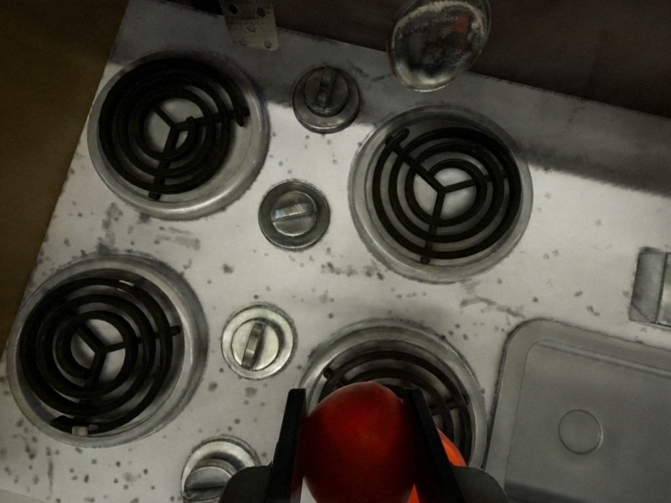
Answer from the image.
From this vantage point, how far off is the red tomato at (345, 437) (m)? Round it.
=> Around 0.08m.
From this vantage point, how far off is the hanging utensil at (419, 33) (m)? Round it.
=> Around 0.13m.
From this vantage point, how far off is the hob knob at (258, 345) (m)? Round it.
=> Around 0.17m.
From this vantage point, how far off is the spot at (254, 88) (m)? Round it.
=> Around 0.20m.
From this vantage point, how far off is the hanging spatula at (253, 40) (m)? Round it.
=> Around 0.15m.
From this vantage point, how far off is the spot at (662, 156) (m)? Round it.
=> Around 0.20m.
